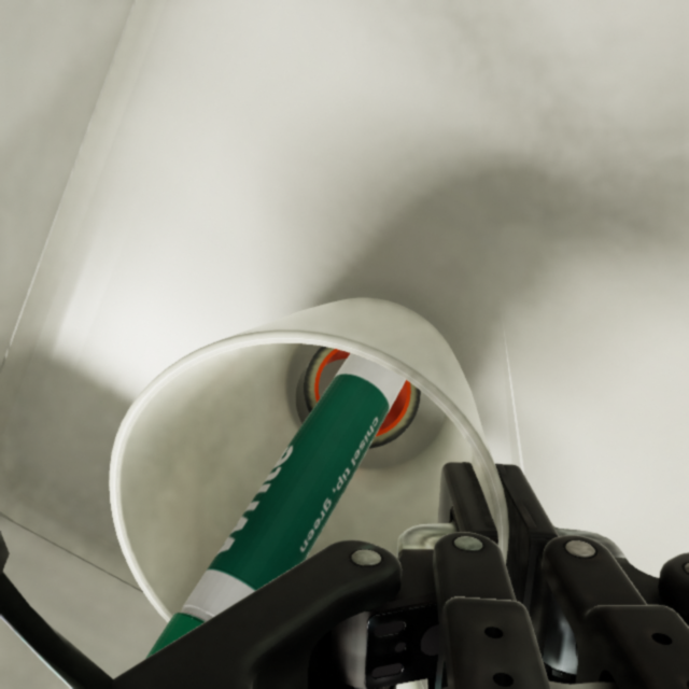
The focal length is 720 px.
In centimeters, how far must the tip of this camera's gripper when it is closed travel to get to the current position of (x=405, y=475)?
7.4

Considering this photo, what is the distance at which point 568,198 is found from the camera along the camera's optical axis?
0.229m

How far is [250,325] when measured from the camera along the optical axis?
254mm

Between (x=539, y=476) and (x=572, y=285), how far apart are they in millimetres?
68

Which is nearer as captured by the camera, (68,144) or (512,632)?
(512,632)

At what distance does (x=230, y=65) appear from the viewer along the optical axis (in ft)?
0.766

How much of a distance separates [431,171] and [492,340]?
6.0cm

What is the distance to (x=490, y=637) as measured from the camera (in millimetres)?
95

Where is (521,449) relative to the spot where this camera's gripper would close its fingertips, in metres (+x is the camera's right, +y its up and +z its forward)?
(0.029, 0.001, 0.080)

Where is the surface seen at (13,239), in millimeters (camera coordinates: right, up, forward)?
(-103, 33, 224)

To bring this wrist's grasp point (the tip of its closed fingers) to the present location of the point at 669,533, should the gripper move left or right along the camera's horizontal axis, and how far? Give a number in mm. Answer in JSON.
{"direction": "right", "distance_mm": 81}

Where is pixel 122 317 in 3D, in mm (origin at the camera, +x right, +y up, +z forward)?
(-80, 10, 259)

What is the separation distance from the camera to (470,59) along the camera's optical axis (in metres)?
0.224

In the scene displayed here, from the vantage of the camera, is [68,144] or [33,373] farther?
[33,373]

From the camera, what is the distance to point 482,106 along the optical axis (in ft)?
0.744

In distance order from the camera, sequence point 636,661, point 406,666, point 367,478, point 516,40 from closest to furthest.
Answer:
1. point 636,661
2. point 406,666
3. point 516,40
4. point 367,478

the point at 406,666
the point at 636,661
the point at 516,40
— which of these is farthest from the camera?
the point at 516,40

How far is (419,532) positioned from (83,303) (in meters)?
0.169

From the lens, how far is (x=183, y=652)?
97 millimetres

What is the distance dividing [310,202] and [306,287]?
0.029 metres

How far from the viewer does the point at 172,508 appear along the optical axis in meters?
0.185

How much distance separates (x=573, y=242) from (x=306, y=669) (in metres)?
0.169

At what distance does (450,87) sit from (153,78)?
0.096 metres

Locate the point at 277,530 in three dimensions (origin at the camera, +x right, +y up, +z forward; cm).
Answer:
(-1.6, -4.4, 17.0)

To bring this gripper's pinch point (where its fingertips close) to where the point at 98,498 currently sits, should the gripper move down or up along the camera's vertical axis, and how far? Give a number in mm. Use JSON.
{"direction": "down", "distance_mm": 23}

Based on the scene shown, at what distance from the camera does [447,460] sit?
22.6cm

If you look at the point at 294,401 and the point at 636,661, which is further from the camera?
the point at 294,401
